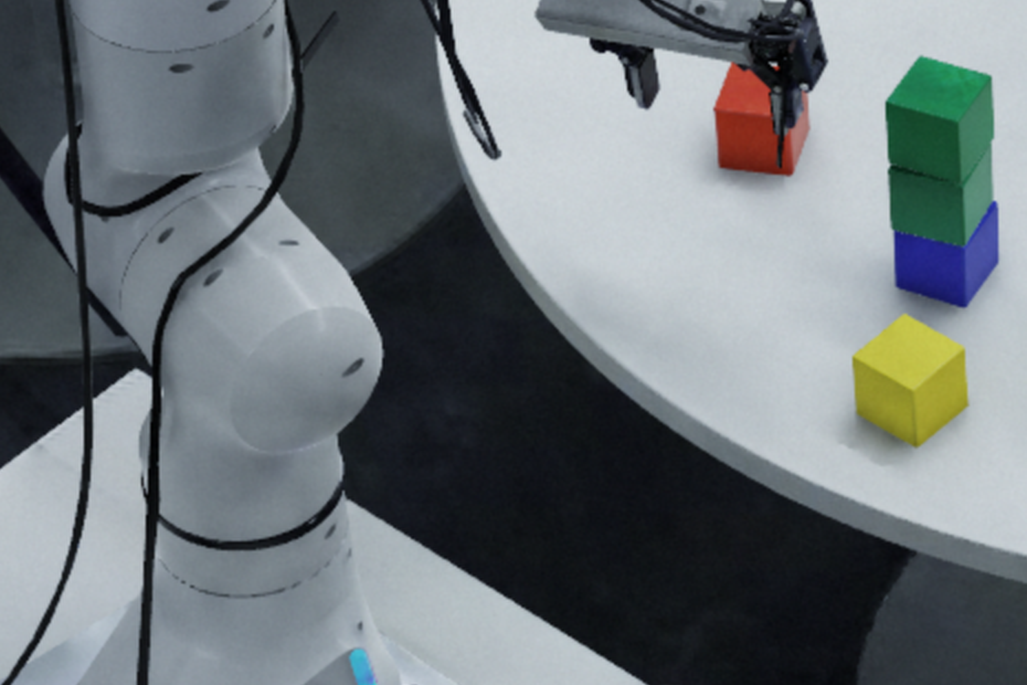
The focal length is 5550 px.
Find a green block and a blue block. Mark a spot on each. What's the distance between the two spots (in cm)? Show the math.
Green block: at (930, 211), depth ≈ 340.2 cm
Blue block: at (917, 275), depth ≈ 344.7 cm
Difference in the image plane ≈ 3.8 cm
Depth difference = 344.7 - 340.2 = 4.5 cm
Distance = sqrt(difference in the image plane^2 + depth difference^2) = sqrt(3.8^2 + 4.5^2) = 5.9 cm
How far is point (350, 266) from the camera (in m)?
4.63
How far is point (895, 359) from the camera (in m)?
3.35
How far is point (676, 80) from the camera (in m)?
3.63
